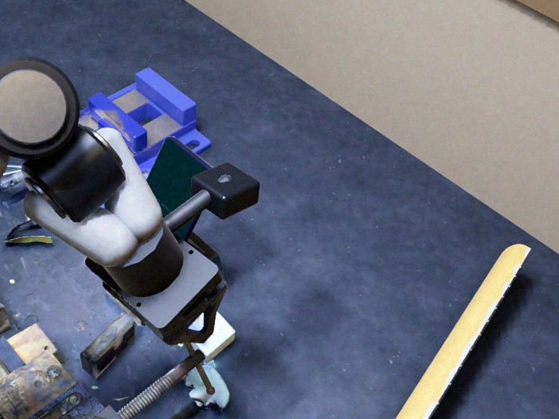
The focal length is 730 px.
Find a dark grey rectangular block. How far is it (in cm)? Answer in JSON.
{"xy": [95, 361], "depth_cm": 73.5}
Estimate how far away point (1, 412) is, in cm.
68.0
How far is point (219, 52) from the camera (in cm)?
112.7
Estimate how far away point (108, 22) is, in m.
1.160
